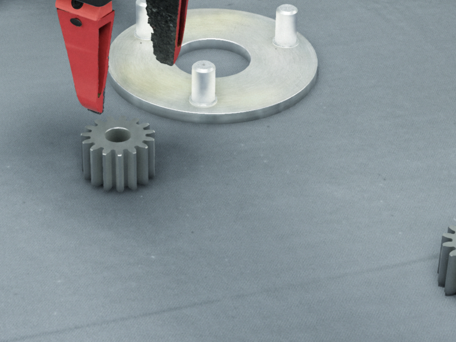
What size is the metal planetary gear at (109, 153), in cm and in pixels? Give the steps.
Physical size ≈ 4.2 cm
Edge pixels: (81, 154), (154, 153)
Size in the image = √((154 − 81)² + (154 − 153)²) = 73 px
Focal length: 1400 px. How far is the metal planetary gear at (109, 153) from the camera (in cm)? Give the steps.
Depth = focal length × physical size / size in the image = 1400 × 4.2 / 73 = 80.5 cm
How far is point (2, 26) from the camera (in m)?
0.960
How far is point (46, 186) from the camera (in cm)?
80.0
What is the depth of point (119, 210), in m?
0.782
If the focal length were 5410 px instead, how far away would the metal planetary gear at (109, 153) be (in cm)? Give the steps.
Depth = focal length × physical size / size in the image = 5410 × 4.2 / 73 = 311.3 cm
